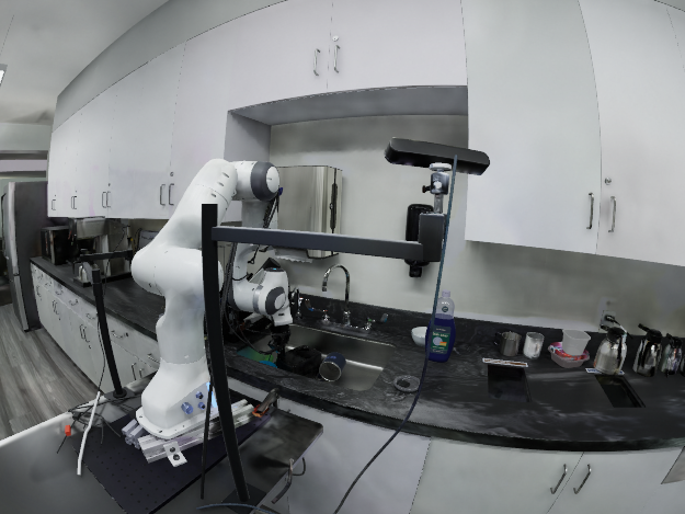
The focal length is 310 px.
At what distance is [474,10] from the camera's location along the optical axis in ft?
2.476

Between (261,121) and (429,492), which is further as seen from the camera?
(261,121)

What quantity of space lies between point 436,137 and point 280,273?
0.822 m

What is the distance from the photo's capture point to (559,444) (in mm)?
577

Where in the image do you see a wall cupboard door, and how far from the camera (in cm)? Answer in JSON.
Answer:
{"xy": [295, 35], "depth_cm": 101.8}

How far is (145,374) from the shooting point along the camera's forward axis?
4.188 ft

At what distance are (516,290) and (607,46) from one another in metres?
1.001

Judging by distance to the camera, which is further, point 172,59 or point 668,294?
point 172,59

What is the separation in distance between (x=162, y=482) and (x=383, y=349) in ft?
3.227

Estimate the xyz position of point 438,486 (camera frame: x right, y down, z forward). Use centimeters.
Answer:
(28.7, 68.6, 73.5)

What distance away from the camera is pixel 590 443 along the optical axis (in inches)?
21.25

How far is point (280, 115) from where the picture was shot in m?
1.303

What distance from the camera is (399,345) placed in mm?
1212

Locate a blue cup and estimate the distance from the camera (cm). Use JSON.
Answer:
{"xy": [330, 365], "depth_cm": 127.9}

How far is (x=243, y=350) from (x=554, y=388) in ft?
3.759

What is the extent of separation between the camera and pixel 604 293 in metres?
0.979

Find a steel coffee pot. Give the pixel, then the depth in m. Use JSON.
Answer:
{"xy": [609, 360], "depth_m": 0.827}

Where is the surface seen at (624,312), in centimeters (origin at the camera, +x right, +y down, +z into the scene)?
(119.9, 23.9, 94.2)

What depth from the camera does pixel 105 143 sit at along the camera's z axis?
66.13 inches

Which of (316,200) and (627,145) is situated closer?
(627,145)
